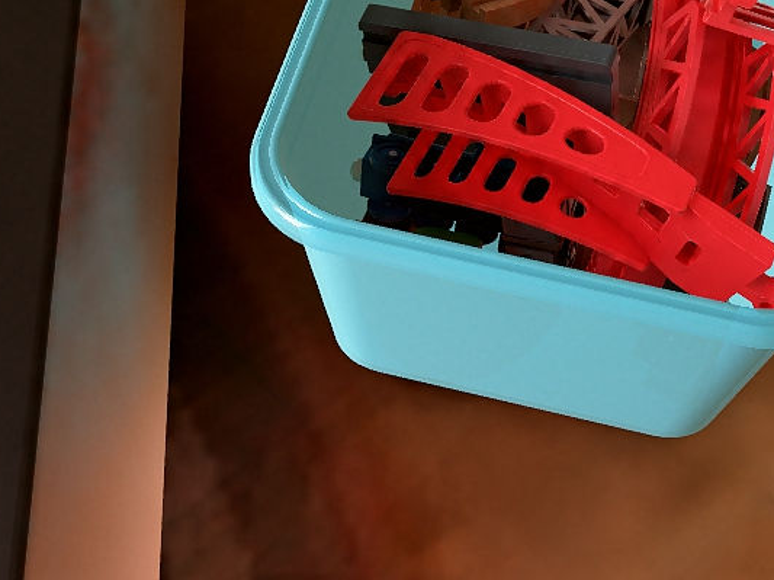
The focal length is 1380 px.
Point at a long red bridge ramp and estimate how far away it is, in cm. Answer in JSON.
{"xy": [599, 167], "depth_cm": 49.6}
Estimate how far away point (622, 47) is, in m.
0.644
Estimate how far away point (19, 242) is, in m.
0.339
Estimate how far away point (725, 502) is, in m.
0.579
